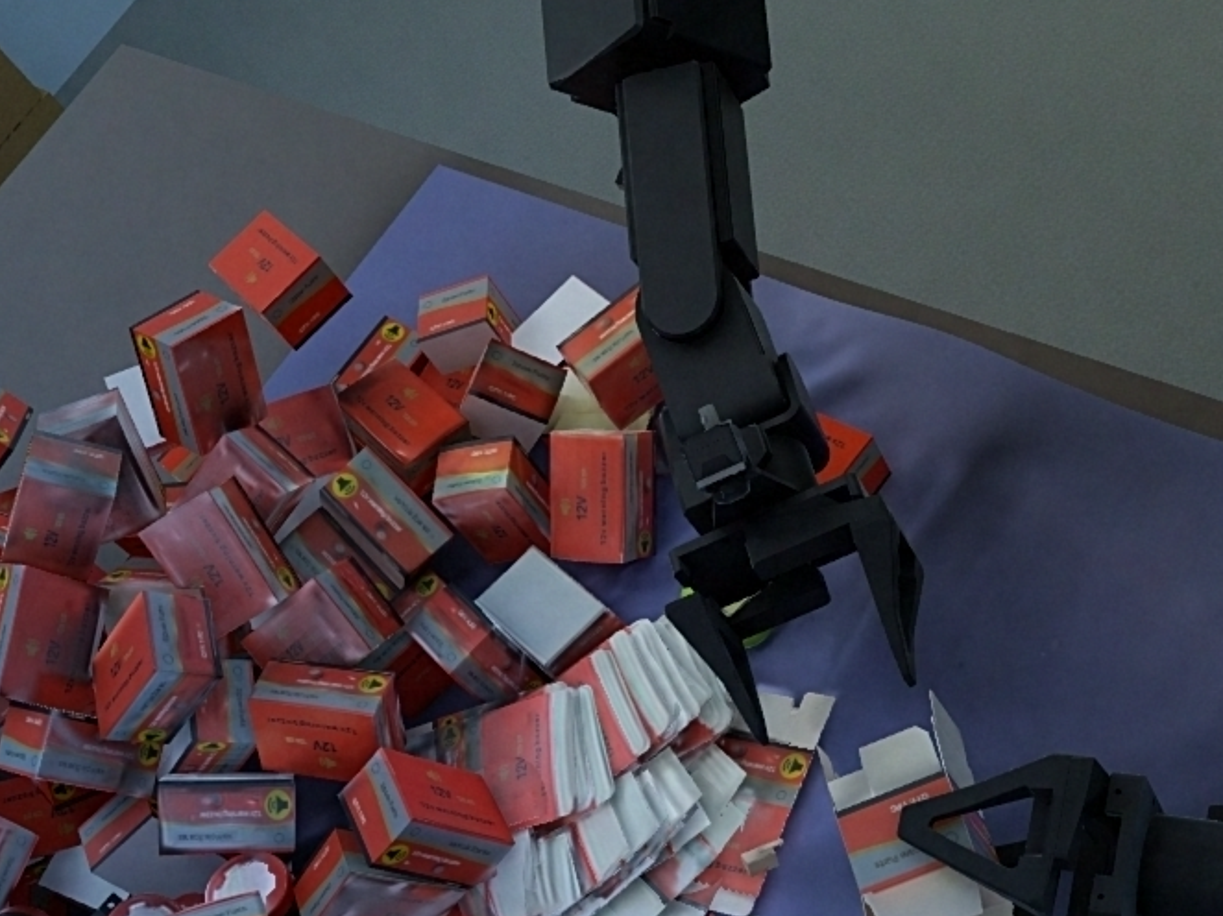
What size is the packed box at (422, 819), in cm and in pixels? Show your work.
True size ≈ 10.4 cm
Edges: (338, 796), (513, 845)
Size in the image = √((513 - 338)² + (845 - 796)²) = 182 px
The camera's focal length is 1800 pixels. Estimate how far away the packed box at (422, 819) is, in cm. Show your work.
Depth = focal length · true size / size in the image = 1800 · 10.4 / 182 = 102.9 cm
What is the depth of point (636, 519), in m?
1.12
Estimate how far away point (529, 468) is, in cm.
116.0
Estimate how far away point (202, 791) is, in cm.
106.3
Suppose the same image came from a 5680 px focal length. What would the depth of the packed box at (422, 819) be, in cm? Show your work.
Depth = focal length · true size / size in the image = 5680 · 10.4 / 182 = 324.6 cm
